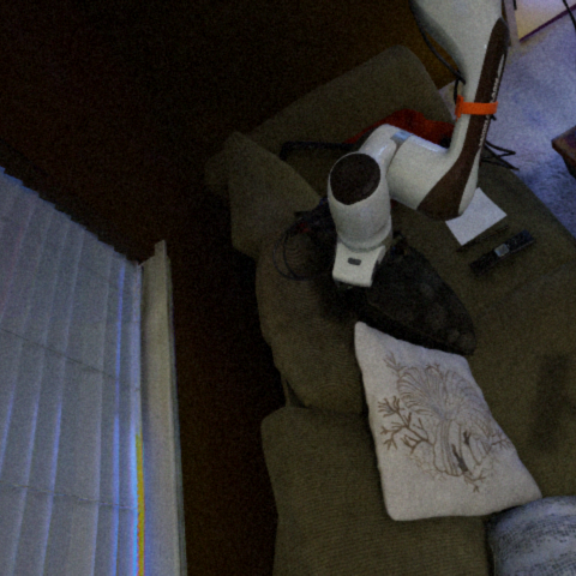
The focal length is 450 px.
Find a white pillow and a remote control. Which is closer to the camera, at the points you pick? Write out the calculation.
White pillow: at (413, 423), depth: about 91.7 cm
Remote control: at (486, 264), depth: about 136.7 cm
Compare the depths: 91.7 < 136.7
Closer to the camera: white pillow
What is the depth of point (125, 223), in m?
1.324
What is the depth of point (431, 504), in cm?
85.8
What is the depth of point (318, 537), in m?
0.760
